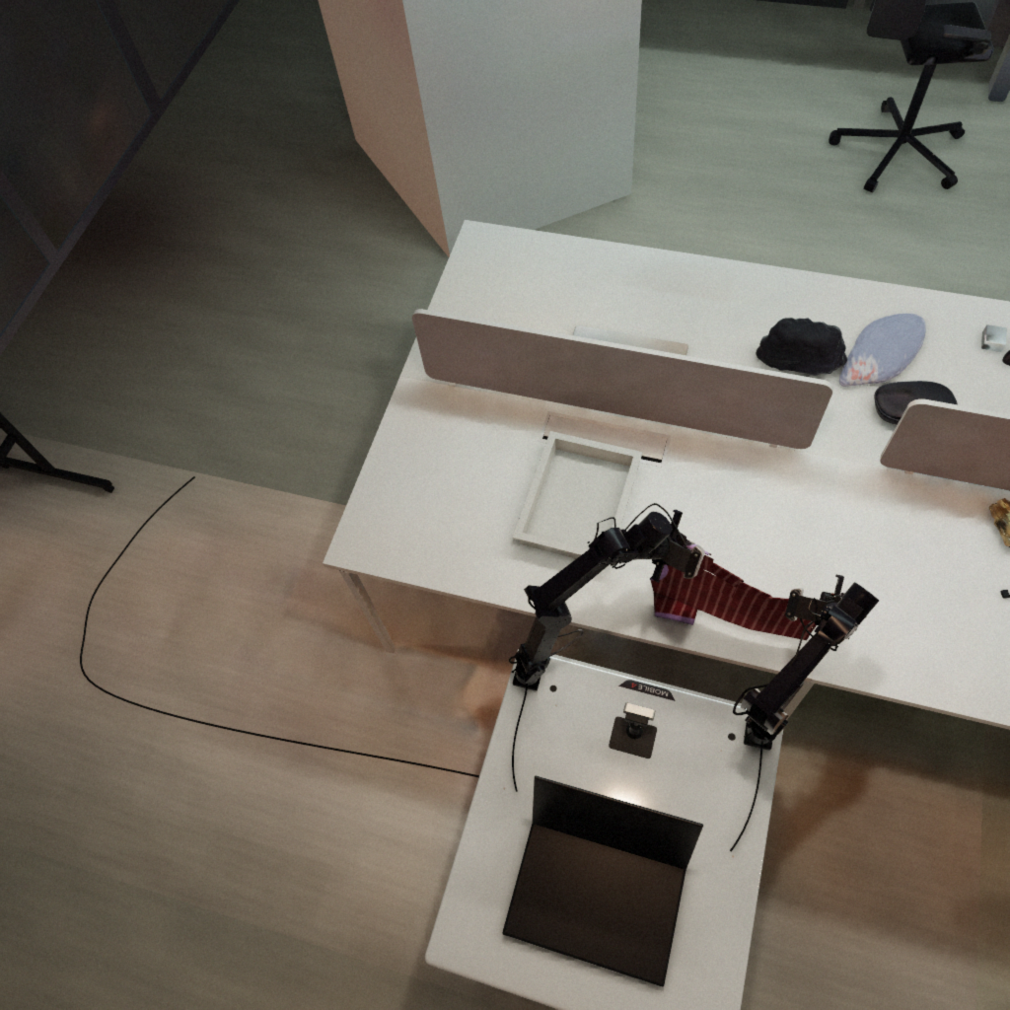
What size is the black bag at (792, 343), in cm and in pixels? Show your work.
Actual span ≈ 25.1 cm
Opposite edges: (761, 339), (845, 352)
Apparent span = sqrt((845 - 761)^2 + (352 - 339)^2) = 85 px
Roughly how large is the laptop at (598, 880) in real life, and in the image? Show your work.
Actual span ≈ 38.0 cm
Opposite edges: (521, 859), (679, 904)
Apparent span = sqrt((679 - 521)^2 + (904 - 859)^2) = 164 px
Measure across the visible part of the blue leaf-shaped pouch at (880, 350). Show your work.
Actual span ≈ 17.2 cm
Opposite edges: (857, 339), (908, 364)
Apparent span = sqrt((908 - 857)^2 + (364 - 339)^2) = 57 px
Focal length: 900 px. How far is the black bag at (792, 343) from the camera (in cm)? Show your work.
Distance = focal length * actual span / apparent span = 900 * 25.1 / 85 = 265.8 cm
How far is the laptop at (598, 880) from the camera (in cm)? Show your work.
Distance = focal length * actual span / apparent span = 900 * 38.0 / 164 = 208.5 cm
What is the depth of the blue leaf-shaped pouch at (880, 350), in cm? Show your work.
Distance = focal length * actual span / apparent span = 900 * 17.2 / 57 = 271.6 cm
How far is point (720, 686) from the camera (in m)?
3.098
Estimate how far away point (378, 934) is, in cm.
279.8
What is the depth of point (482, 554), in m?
2.582
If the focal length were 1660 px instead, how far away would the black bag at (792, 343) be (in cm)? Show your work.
Distance = focal length * actual span / apparent span = 1660 * 25.1 / 85 = 490.2 cm
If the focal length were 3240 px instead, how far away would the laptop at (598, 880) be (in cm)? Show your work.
Distance = focal length * actual span / apparent span = 3240 * 38.0 / 164 = 750.7 cm
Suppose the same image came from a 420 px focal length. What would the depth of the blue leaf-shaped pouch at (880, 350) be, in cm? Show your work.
Distance = focal length * actual span / apparent span = 420 * 17.2 / 57 = 126.7 cm
